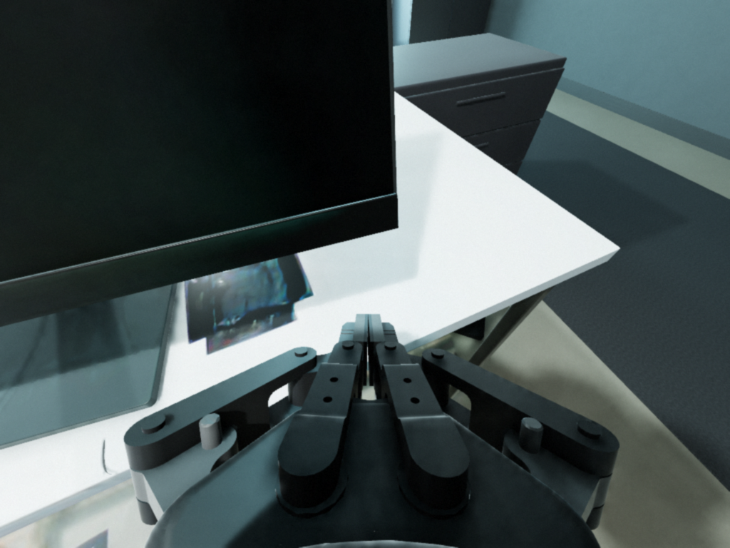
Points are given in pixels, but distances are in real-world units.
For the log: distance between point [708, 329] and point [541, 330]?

65.6 centimeters

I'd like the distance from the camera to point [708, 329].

108.8 centimeters

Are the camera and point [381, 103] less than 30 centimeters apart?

Yes

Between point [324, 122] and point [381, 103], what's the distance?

3.2 centimeters

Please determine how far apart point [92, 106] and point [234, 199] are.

6.3 centimeters

